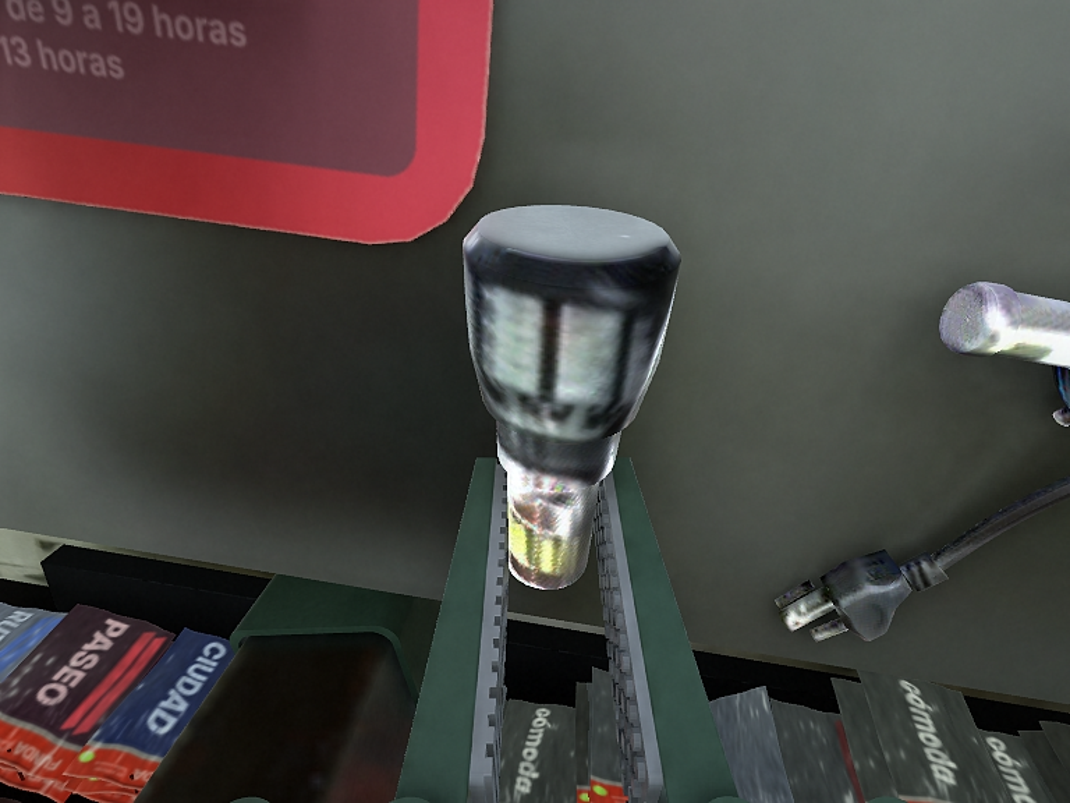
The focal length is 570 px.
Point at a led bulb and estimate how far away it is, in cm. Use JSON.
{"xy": [605, 292], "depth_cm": 8.4}
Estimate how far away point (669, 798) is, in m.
0.076
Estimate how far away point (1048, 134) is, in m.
0.128
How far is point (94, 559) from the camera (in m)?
1.620
